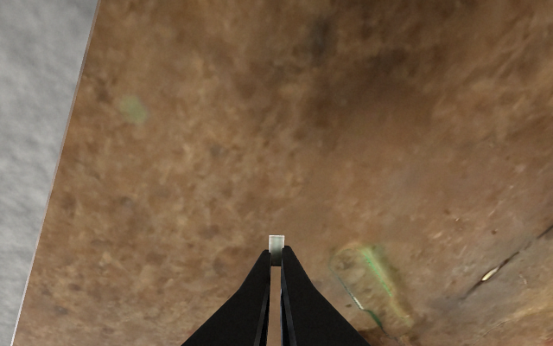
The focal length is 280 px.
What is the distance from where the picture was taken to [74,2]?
80.7 centimetres

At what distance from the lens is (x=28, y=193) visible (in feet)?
3.580

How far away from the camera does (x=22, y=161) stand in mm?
1032

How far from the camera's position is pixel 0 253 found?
48.32 inches

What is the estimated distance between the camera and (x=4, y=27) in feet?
2.755

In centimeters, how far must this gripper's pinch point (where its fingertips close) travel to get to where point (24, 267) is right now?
165.5

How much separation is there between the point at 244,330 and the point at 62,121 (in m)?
1.174

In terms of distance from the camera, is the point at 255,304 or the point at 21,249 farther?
the point at 21,249

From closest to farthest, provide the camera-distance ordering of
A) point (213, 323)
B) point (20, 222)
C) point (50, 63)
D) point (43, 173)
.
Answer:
1. point (213, 323)
2. point (50, 63)
3. point (43, 173)
4. point (20, 222)

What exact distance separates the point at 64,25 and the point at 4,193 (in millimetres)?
717

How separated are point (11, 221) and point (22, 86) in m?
0.597

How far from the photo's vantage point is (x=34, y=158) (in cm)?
102.6

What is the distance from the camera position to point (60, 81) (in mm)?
905

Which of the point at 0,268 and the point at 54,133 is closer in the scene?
the point at 54,133

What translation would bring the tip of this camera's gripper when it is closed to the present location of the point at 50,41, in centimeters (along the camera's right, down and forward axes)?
(-68.4, -43.2, 74.0)

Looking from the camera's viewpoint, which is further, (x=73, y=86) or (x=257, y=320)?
(x=73, y=86)

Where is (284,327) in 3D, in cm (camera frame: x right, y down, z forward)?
(0.3, 5.1, 9.3)

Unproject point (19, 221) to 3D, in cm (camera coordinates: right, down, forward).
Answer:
(-105.0, 19.9, 115.2)

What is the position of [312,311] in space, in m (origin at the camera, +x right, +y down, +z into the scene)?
(0.008, 0.032, 0.065)

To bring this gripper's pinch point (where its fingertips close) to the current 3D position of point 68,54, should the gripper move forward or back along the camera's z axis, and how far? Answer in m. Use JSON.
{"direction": "forward", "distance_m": 0.755}

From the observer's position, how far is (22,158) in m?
1.027

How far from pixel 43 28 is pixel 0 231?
2.892 ft

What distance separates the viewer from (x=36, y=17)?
0.827m

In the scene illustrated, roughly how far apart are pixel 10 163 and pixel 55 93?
0.356 m

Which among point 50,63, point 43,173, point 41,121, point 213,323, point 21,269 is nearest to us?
point 213,323

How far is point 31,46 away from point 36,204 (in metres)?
0.603

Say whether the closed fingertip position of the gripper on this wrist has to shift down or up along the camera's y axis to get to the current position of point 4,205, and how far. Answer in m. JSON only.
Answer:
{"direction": "down", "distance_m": 0.093}
